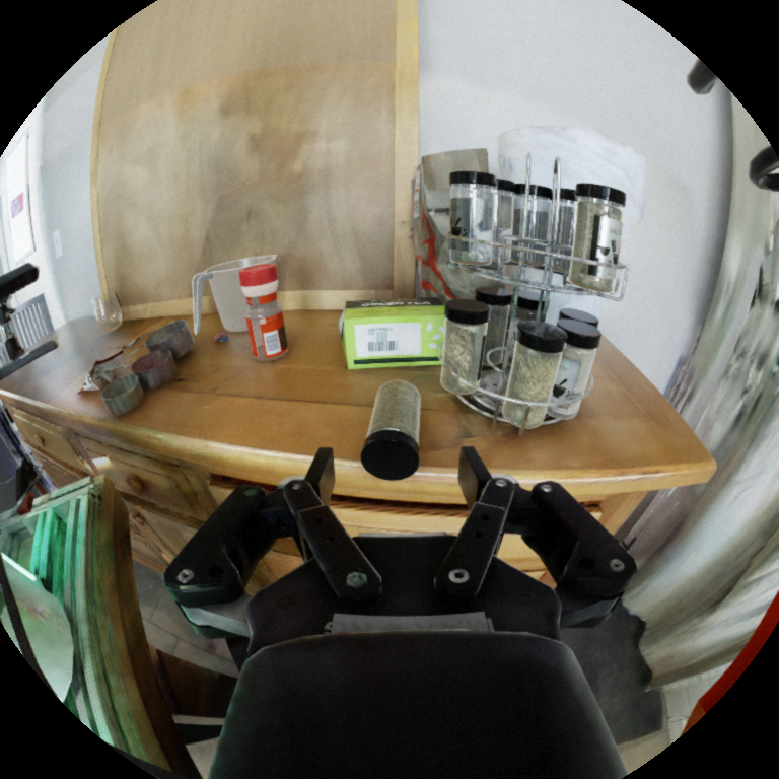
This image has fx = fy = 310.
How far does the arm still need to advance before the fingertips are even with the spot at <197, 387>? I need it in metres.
about 0.193 metres

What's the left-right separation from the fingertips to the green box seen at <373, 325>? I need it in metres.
0.023 metres to the left

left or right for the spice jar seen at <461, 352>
right

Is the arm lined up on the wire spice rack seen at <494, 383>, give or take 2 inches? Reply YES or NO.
NO

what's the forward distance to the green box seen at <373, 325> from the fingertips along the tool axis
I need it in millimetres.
about 220 millimetres

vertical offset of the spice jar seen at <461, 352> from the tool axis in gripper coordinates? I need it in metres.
0.040 metres up

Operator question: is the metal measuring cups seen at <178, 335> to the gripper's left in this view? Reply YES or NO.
YES

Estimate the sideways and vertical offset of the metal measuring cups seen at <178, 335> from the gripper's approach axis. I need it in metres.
0.335 metres to the left; 0.060 metres up

